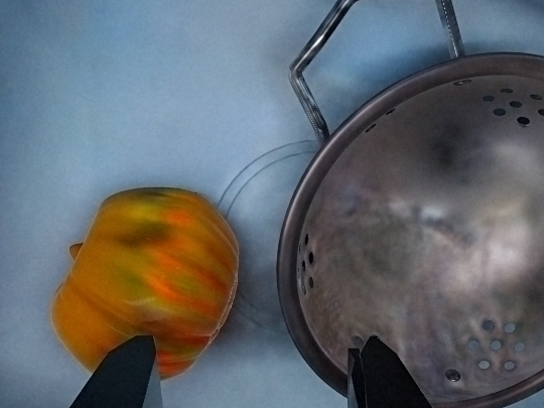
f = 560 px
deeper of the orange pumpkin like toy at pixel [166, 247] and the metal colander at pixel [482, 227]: metal colander
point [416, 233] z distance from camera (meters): 0.173
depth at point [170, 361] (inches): 6.0
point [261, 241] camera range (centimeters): 17.7
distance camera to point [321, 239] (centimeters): 15.9
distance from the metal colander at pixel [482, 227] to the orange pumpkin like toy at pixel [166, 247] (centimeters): 9.6
